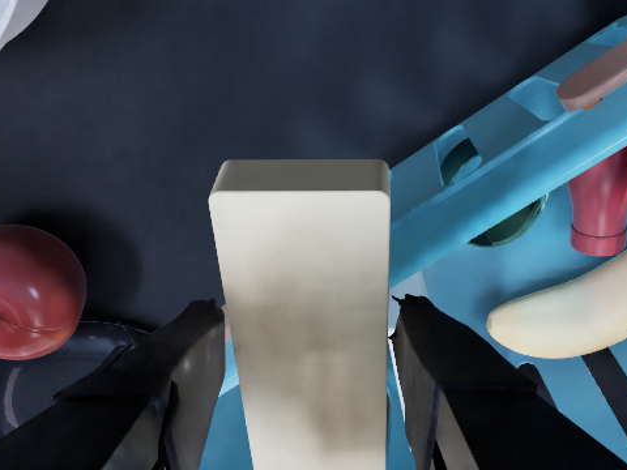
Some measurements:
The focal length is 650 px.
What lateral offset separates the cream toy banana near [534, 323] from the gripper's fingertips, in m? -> right 0.085m
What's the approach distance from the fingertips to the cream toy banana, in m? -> about 0.114m
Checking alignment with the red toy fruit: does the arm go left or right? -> left
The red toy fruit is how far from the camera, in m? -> about 0.242m
